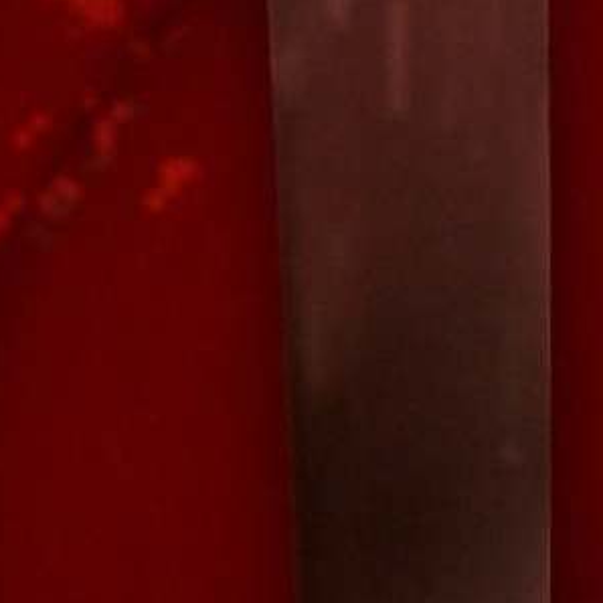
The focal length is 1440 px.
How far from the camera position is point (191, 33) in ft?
0.591

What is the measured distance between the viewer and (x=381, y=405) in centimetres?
14.4

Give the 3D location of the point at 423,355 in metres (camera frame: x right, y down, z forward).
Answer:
(0.012, 0.005, 0.143)

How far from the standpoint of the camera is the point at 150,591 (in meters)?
0.178

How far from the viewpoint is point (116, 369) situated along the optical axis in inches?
7.11

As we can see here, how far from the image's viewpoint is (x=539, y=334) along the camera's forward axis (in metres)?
0.150

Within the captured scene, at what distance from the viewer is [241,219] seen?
178mm

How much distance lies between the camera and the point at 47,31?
0.550 ft

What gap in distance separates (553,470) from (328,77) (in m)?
0.055

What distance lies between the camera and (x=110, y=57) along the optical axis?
17.9cm

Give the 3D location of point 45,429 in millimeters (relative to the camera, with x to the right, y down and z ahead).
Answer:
(-32, 16, 182)

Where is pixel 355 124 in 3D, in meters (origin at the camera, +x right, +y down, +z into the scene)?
(0.005, -0.018, 0.145)

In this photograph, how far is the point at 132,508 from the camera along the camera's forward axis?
17.9 cm
